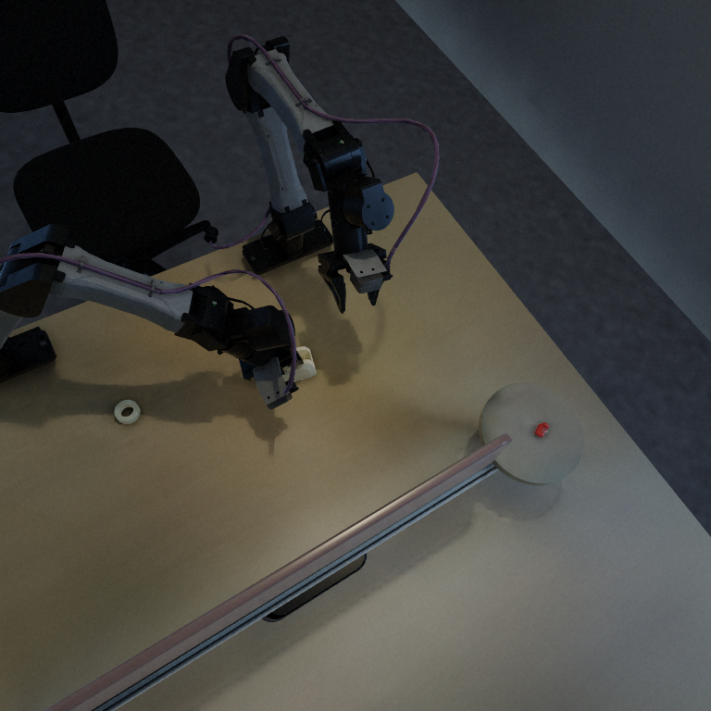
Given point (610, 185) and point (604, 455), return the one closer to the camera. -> point (604, 455)
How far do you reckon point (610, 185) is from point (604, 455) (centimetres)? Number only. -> 157.0
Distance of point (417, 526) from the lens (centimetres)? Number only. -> 105.6
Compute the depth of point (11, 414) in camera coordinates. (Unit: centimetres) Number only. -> 106.8
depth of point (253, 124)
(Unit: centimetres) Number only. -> 103.4
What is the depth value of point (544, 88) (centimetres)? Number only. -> 240.9
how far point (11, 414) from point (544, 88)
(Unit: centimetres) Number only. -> 232.7
